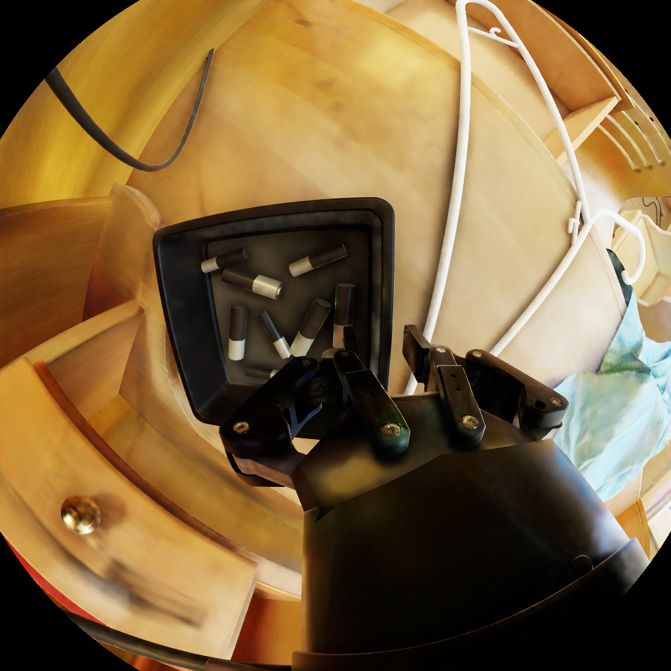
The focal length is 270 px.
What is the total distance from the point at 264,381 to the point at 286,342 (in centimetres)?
5.2

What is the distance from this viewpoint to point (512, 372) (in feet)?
0.332

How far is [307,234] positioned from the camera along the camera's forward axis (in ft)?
0.622

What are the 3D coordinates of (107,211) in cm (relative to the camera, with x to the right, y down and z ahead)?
(-23.2, -12.6, 18.0)

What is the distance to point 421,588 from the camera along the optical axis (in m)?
0.023

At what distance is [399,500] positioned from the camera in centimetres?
3.9

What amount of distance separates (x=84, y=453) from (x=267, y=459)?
0.123m

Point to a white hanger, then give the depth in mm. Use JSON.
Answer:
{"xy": [462, 149], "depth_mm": 143}

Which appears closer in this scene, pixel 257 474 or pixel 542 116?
pixel 257 474

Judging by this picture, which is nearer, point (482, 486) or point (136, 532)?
point (482, 486)

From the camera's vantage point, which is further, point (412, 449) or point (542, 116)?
point (542, 116)

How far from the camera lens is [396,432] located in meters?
0.071

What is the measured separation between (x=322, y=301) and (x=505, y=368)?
137 mm

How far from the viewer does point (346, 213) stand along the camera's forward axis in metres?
0.143

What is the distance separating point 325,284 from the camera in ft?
0.665

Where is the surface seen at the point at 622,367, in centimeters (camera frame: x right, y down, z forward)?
(29.7, 3.3, 16.1)

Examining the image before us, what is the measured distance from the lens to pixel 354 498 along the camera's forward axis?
45 millimetres

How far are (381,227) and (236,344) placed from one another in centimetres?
15.3

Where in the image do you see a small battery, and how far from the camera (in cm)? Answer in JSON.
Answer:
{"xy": [274, 335], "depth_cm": 21.5}
